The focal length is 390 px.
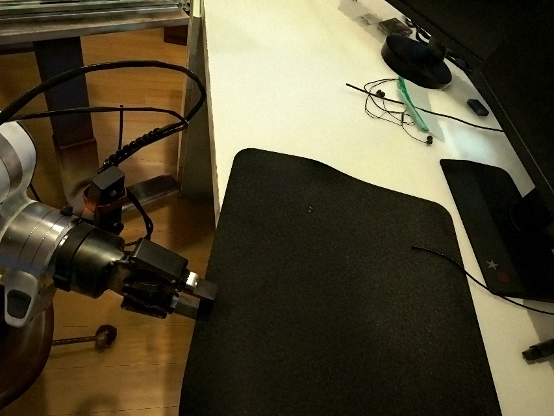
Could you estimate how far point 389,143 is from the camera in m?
0.798

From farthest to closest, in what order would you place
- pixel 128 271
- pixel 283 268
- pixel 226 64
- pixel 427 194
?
pixel 226 64
pixel 427 194
pixel 283 268
pixel 128 271

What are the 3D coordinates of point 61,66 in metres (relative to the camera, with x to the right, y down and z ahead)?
(-0.459, -0.301, 0.837)

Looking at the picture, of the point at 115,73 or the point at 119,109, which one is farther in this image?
the point at 115,73

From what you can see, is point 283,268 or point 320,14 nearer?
point 283,268

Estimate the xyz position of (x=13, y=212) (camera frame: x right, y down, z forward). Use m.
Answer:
(-0.278, 0.005, 0.415)

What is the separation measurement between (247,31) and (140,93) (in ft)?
3.413

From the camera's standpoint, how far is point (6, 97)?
1.560 m

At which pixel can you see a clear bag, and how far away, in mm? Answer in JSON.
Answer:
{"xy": [411, 97], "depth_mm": 928}

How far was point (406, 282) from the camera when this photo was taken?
1.910 ft

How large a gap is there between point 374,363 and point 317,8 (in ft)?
3.234

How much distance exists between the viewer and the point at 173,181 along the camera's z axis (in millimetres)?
1406

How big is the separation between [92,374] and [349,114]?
94.1 cm

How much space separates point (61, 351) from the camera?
3.499 feet

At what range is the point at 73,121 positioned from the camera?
3.108ft

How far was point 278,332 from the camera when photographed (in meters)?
0.479

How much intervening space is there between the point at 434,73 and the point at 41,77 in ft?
3.062

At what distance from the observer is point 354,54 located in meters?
0.998
